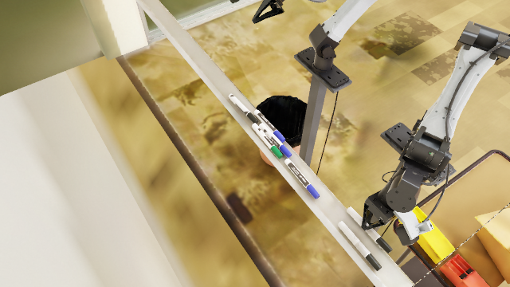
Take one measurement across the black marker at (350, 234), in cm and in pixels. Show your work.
Actual size: about 9.8 cm
Edge pixels: (339, 222), (367, 254)
Size in pixels = sqrt((367 - 339)^2 + (254 - 222)^2) = 43 px
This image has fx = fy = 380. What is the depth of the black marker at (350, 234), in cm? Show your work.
Distance from the camera = focal length * actual size / size in pixels = 380 * 9.8 / 43 = 86.6 cm
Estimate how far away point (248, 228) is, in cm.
179.9
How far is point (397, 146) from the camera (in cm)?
108.5
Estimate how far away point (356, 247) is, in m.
0.906
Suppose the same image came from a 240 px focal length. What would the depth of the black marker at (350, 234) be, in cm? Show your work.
Distance from the camera = focal length * actual size / size in pixels = 240 * 9.8 / 43 = 54.7 cm
